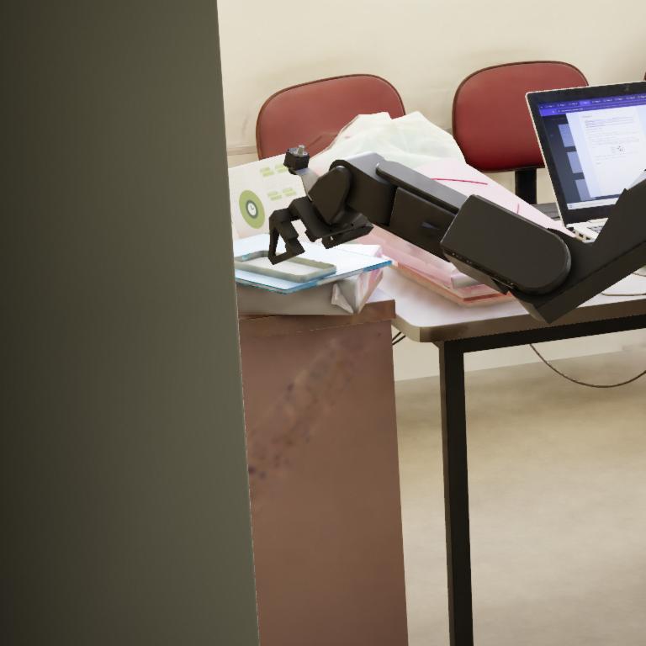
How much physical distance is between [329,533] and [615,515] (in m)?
1.256

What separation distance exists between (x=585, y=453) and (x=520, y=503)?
1.088 feet

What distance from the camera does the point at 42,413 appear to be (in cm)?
115.9

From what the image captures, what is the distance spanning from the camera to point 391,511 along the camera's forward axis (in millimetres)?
2950

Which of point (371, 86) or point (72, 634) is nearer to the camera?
point (72, 634)

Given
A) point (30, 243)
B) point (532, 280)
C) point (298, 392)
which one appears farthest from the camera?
point (298, 392)

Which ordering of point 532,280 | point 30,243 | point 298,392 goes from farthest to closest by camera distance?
1. point 298,392
2. point 532,280
3. point 30,243

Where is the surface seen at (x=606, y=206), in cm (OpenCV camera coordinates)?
(47.6, -19.5, 331.2)

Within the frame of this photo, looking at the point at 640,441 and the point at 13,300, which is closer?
the point at 13,300

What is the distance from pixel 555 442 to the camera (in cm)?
447.9

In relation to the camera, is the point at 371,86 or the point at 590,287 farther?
the point at 371,86

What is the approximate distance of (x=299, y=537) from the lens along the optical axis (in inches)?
114.62

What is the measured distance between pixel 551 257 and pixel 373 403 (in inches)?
21.78

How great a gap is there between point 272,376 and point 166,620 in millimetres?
1633

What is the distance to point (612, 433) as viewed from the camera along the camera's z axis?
177.72 inches

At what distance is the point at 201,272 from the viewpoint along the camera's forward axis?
1.163m

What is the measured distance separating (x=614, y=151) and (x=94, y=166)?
2.320 meters

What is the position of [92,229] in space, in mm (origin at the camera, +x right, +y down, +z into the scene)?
(-133, -54, 1139)

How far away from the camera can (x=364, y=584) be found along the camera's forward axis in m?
2.962

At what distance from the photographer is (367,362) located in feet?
9.465

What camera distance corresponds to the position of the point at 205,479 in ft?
3.925

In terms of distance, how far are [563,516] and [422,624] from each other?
58.5cm

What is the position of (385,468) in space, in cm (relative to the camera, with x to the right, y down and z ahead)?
(9.3, 21.6, 293.1)
